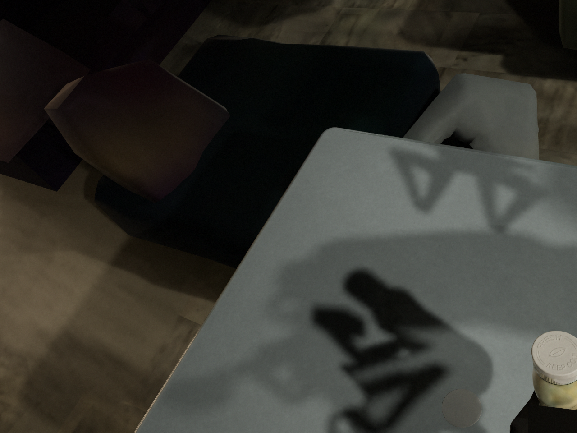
- depth at point (138, 316): 198 cm
- point (351, 370) range from camera: 80 cm
- point (52, 396) range from camera: 191 cm
- depth reading for point (327, 50): 200 cm
- depth reading for point (157, 134): 177 cm
- point (103, 416) z-depth: 180 cm
- point (397, 54) z distance from camera: 186 cm
